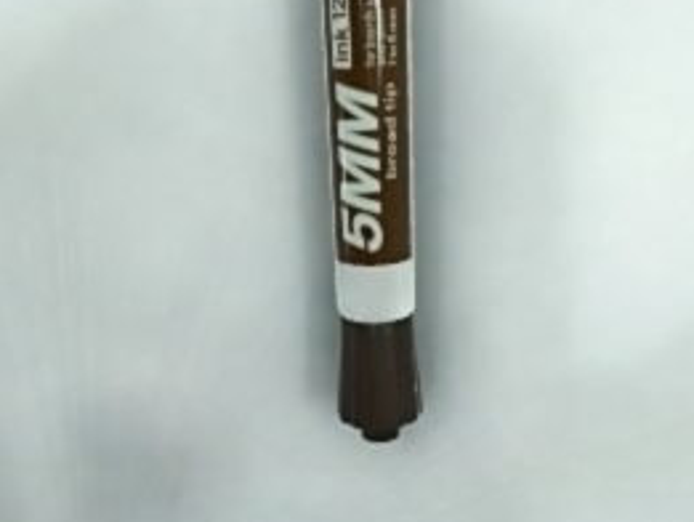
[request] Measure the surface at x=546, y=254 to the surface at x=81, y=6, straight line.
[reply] Around 113 mm.
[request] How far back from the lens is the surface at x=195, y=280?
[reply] Roughly 235 mm from the viewpoint.
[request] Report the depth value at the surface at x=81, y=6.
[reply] 222 mm from the camera.
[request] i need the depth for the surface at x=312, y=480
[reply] It's 246 mm away.
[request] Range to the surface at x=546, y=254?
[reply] It's roughly 225 mm from the lens.
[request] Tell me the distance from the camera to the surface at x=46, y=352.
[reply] The depth is 244 mm.
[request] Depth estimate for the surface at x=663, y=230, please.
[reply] 221 mm from the camera.
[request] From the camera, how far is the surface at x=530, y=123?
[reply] About 218 mm from the camera.
